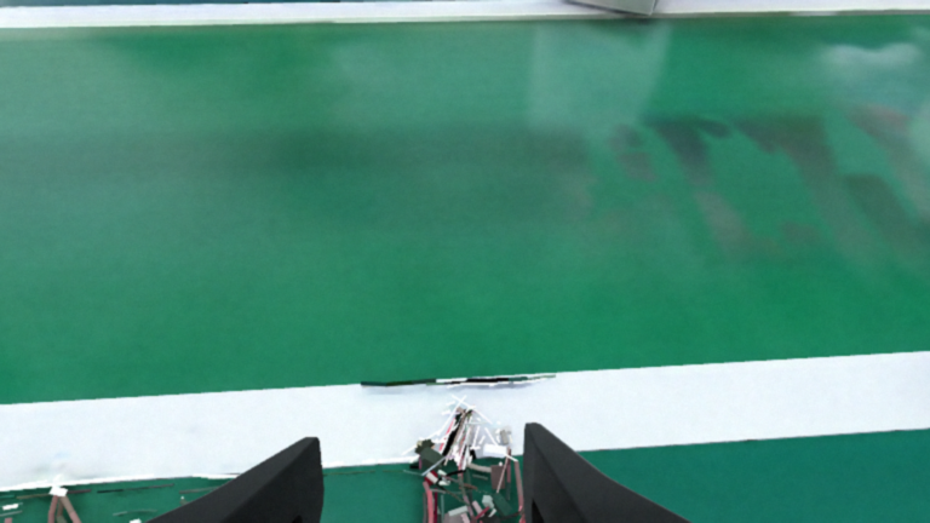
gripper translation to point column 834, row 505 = Right: 0.158 meters, down: 0.099 meters and forward: 0.102 meters.
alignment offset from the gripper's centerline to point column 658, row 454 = Right: 0.091 meters and down: 0.089 meters.
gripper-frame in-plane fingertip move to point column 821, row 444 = Right: 0.163 meters and down: 0.088 meters.
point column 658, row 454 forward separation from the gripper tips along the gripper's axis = 0.121 meters.
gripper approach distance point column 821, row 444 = 0.126 meters.
